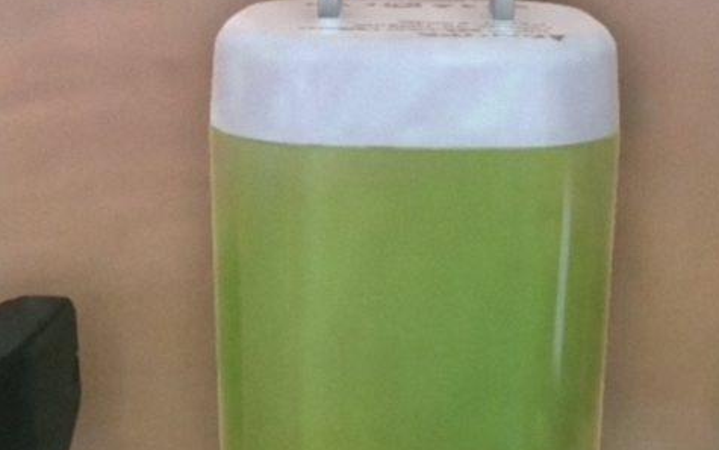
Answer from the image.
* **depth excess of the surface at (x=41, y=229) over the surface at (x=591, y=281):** 2.9 cm
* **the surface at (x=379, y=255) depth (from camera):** 8.4 cm
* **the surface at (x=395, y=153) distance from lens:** 8.2 cm
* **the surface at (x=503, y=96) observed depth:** 8.2 cm
